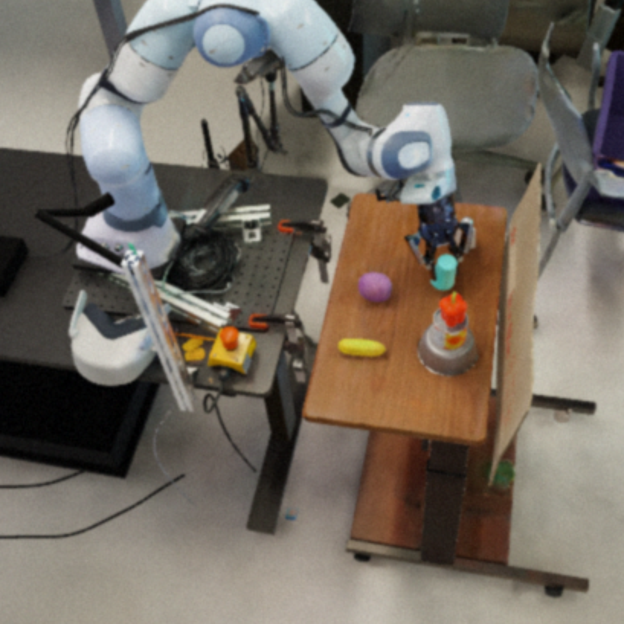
**Question:** I want to know how far the spot at pixel (x=612, y=609) is from the camera. Give it in metres. Reply in plain English.
**Answer:** It's about 2.20 m away.

**Question:** I want to know how far the purple rounded toy at (x=377, y=283) is from the camera. Give it in metres. Reply in plain English.
**Answer:** It's about 1.81 m away.

**Question:** I want to know how far the white equipment at (x=127, y=340) is from the camera. Give it in metres. Reply in plain English.
**Answer:** It's about 1.76 m away.

**Question:** I want to know how far the grey chair at (x=577, y=145) is from the camera. Give it in metres. Reply in plain English.
**Answer:** It's about 2.17 m away.

**Question:** I want to know how far the cardboard sheet at (x=517, y=313) is from the camera. Give it in metres. Reply in plain English.
**Answer:** It's about 1.75 m away.

**Question:** I want to know how far the spot at pixel (x=186, y=35) is from the camera. Give it in metres. Reply in plain English.
**Answer:** It's about 1.49 m away.

**Question:** How far does the camera sit from the turquoise cup at (x=447, y=264)? Give it in metres. Reply in plain English.
**Answer:** 1.78 m, roughly.

**Question:** Depth of the spot at pixel (x=537, y=147) from the viewer? Give it in metres. Reply in plain English.
**Answer:** About 3.19 m from the camera.

